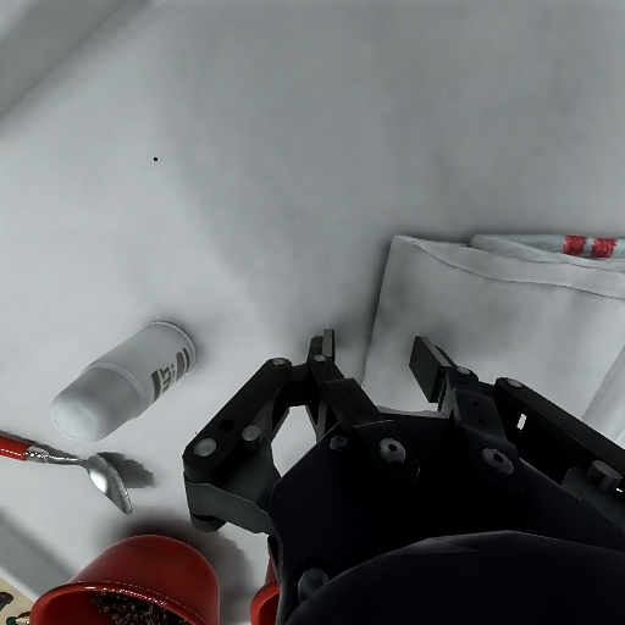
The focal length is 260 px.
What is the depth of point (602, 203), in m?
0.135
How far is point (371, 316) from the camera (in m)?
0.164
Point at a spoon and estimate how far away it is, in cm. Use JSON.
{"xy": [122, 501], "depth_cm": 21.7}
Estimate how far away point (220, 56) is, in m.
0.127
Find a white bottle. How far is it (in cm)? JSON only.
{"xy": [95, 403], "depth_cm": 11.5}
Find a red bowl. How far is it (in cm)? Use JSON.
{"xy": [172, 565], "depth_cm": 22.0}
